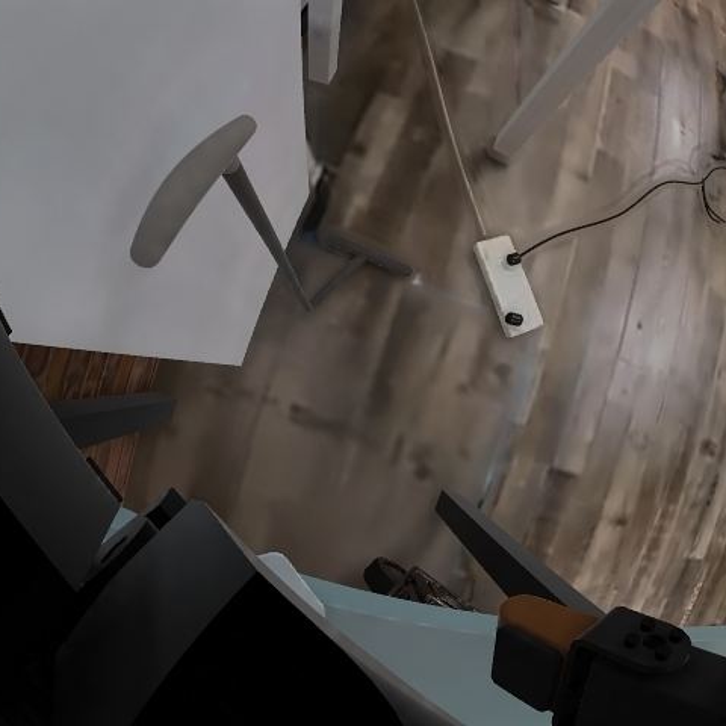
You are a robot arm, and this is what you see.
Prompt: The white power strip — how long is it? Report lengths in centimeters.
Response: 21.9 centimetres end to end.

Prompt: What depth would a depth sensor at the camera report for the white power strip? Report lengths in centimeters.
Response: It's roughly 95.5 centimetres from the lens.

